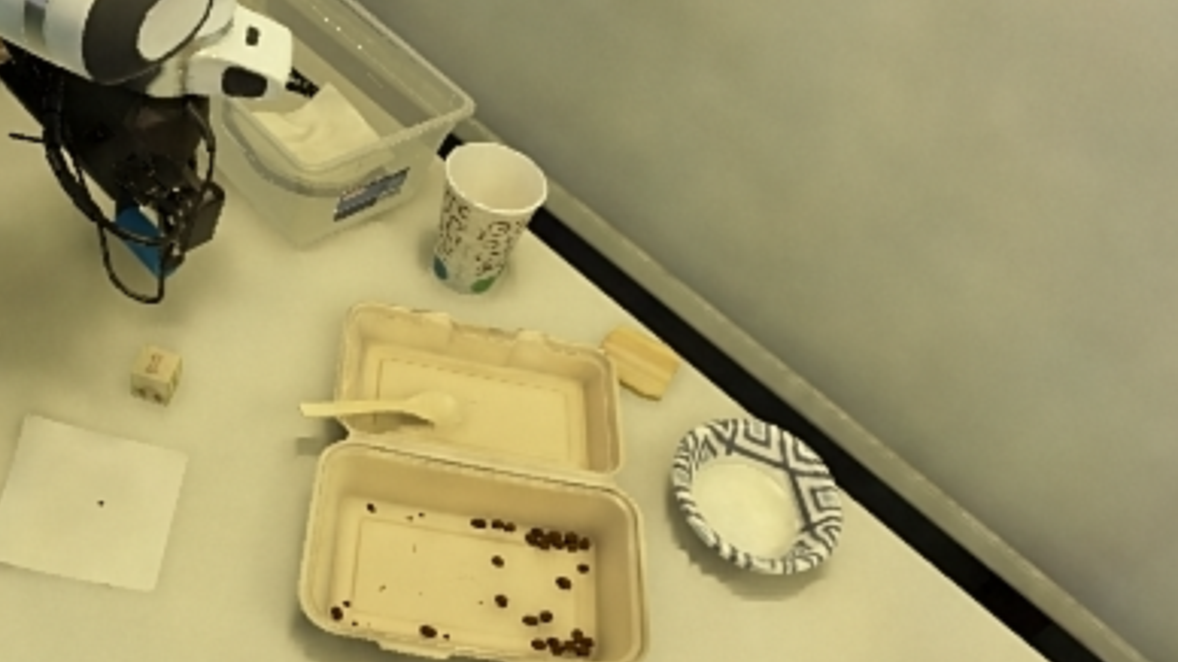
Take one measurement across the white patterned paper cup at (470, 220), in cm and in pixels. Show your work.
Real size ≈ 13.0 cm
Edge pixels: (437, 277), (513, 150)
Apparent size = √((513 − 437)² + (277 − 150)²) = 148 px
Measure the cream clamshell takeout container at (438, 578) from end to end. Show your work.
Real size ≈ 24.4 cm
Edge pixels: (316, 465), (643, 515)
Apparent size = √((643 − 316)² + (515 − 465)²) = 331 px
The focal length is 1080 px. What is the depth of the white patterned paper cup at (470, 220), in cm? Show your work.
Depth = focal length × real size / apparent size = 1080 × 13.0 / 148 = 94.9 cm
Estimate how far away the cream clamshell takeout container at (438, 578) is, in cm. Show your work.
Depth = focal length × real size / apparent size = 1080 × 24.4 / 331 = 79.6 cm
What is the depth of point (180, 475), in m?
0.73
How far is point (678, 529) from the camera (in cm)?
83.3
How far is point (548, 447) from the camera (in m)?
0.85
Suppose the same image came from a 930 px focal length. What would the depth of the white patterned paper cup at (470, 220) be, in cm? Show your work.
Depth = focal length × real size / apparent size = 930 × 13.0 / 148 = 81.7 cm
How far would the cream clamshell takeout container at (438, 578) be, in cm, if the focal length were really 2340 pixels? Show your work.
Depth = focal length × real size / apparent size = 2340 × 24.4 / 331 = 172.5 cm
